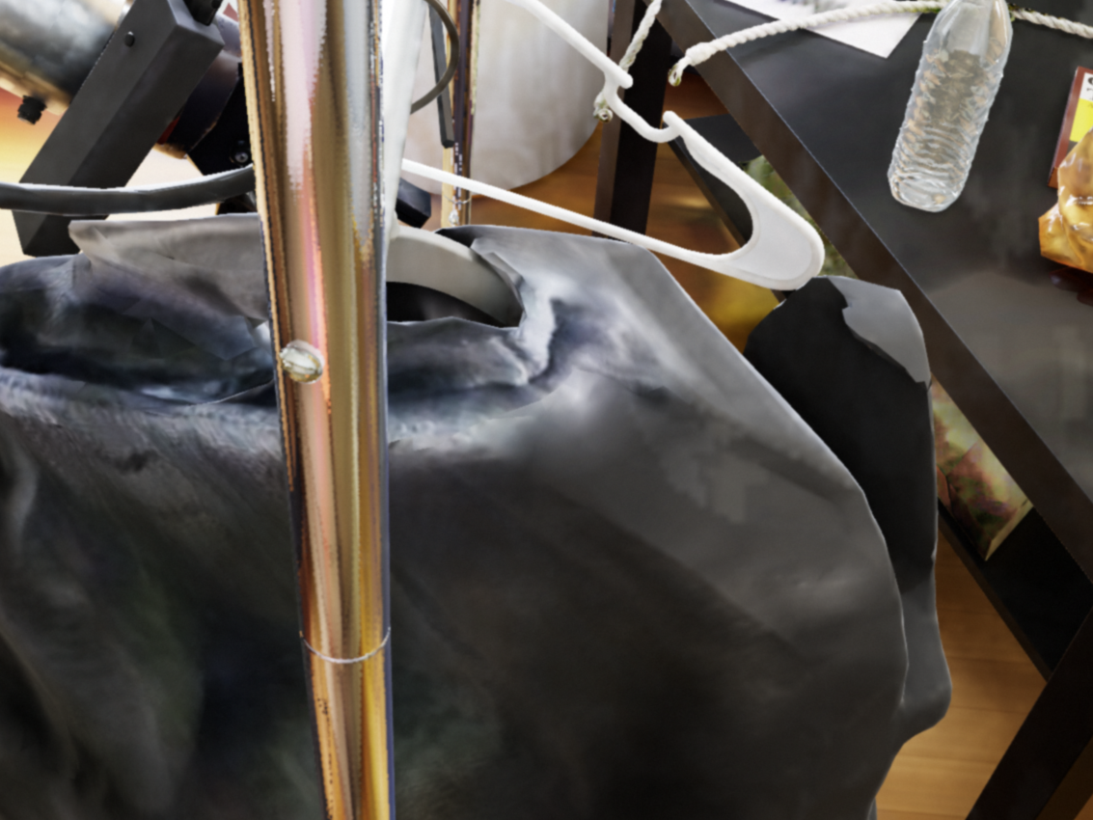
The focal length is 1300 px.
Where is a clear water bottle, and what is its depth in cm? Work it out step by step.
Position in the image: (939, 178)
Endpoints: (915, 73), (995, 95)
Size in the image = sqrt((995 - 915)**2 + (95 - 73)**2) = 83 px
Actual size ~ 6.2 cm
Distance = focal length * actual size / size in the image = 1300 * 6.2 / 83 = 97.1 cm
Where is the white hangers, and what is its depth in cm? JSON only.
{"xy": [774, 246], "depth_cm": 64.0}
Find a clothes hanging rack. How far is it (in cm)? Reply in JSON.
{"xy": [323, 336], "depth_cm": 27.9}
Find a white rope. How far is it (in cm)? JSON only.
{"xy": [1066, 26], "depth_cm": 127.7}
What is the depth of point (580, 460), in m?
0.467
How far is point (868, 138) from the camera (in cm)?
111.9
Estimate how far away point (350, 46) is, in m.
0.233
